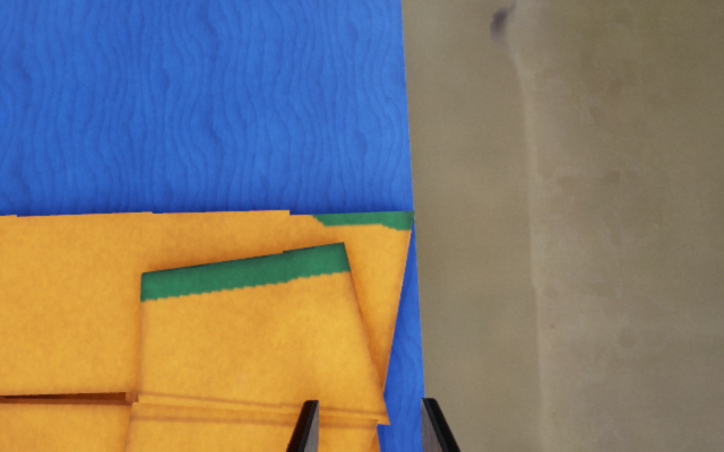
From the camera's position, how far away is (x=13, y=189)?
0.14 m

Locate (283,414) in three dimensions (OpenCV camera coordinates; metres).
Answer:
(-0.036, 0.087, 0.114)

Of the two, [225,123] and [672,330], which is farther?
[672,330]

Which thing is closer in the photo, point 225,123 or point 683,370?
point 225,123

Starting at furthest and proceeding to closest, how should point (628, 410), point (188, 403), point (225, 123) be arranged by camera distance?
point (628, 410), point (225, 123), point (188, 403)

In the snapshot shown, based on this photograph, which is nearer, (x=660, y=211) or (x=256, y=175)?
(x=256, y=175)

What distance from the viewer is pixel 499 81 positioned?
0.22 m

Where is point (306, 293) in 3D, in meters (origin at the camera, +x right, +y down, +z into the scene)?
(-0.026, 0.031, 0.115)

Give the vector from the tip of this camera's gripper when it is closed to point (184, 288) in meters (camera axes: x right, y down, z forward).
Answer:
(-0.087, -0.056, 0.008)

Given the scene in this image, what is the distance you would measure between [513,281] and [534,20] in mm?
238

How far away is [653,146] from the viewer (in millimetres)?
216

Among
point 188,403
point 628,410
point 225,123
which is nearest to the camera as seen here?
point 188,403

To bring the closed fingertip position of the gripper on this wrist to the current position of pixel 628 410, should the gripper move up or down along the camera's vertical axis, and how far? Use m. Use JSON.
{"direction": "down", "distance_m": 0.067}

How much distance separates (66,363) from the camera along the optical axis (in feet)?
0.39

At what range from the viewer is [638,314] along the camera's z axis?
0.21 m

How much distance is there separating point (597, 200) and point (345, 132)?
231 millimetres

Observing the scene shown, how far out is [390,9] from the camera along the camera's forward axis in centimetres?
13.7

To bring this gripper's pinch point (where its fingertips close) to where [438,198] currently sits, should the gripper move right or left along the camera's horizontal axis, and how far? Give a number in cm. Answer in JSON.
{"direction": "right", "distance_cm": 6.4}

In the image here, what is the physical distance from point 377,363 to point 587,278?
209mm

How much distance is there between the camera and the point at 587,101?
0.22 m

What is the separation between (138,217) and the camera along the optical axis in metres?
0.12

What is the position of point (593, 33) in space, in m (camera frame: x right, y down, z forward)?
(0.210, -0.175, 0.224)

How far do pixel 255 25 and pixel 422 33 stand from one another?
0.524 ft

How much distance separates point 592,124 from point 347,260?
0.26 metres

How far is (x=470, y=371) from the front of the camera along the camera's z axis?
0.21m

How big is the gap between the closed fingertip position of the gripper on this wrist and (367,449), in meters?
0.01

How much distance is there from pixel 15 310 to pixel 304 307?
144mm
